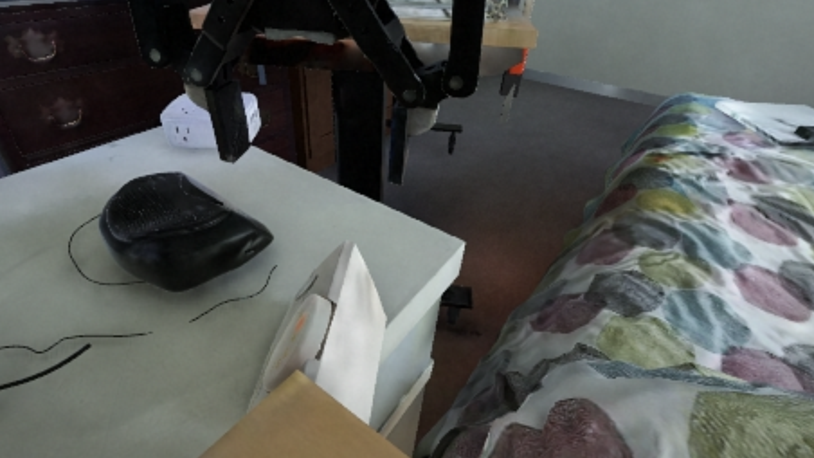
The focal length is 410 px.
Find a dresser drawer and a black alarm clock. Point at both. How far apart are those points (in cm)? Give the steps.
Dresser drawer: at (51, 127), depth ≈ 93.0 cm
Black alarm clock: at (143, 228), depth ≈ 30.7 cm
Offset across the image ≈ 61.7 cm
Depth offset = 93.0 - 30.7 = 62.3 cm
Distance = sqrt(offset across the image^2 + depth offset^2) = sqrt(61.7^2 + 62.3^2) = 87.7 cm
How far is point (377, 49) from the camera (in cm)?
15.6
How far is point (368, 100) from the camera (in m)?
0.792
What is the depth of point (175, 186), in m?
0.352
